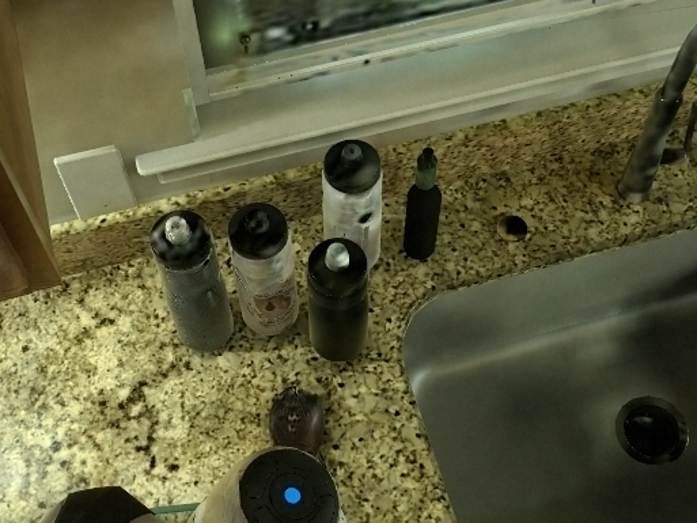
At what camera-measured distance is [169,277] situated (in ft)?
3.830

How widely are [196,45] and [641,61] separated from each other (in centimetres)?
56.3

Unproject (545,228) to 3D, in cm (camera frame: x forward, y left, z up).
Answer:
(142.6, -26.5, 4.4)

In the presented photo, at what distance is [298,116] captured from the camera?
4.186 ft

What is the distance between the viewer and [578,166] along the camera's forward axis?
1.475 m

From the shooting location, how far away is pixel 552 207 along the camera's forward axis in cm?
144.3

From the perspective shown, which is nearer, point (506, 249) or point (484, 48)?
point (484, 48)

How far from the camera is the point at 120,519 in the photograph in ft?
2.241

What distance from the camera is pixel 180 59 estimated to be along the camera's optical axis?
1126mm

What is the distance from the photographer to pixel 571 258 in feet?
4.660

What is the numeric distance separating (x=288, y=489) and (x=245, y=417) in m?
0.617

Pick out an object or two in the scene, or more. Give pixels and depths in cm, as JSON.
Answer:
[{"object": "small black bottle", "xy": [427, 205], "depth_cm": 128.9}, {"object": "grey water bottle", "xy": [193, 296], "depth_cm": 121.0}, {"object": "white patterned water bottle", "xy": [265, 295], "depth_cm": 124.5}, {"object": "dark brown utensil", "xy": [296, 404], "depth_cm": 129.4}]

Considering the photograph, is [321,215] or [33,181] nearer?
[33,181]

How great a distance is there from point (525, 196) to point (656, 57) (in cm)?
25.1

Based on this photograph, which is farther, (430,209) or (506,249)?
(506,249)

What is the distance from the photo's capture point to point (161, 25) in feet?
3.524

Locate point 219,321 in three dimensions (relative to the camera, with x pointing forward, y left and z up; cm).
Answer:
(128.0, 15.6, -7.2)

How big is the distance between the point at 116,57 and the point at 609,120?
68.4cm
